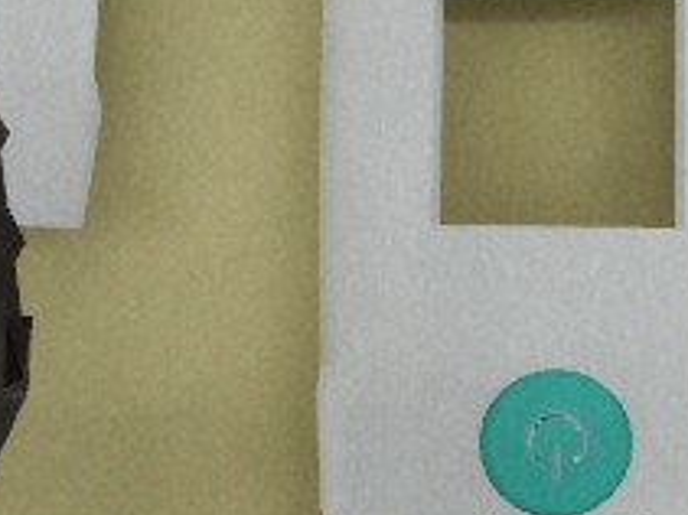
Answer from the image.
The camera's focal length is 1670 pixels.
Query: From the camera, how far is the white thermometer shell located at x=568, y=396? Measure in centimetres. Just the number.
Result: 13.1
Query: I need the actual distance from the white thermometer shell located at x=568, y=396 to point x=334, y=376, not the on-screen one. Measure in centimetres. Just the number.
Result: 2.0
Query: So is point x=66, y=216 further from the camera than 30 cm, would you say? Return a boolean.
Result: False
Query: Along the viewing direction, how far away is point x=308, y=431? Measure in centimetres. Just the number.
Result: 14.4
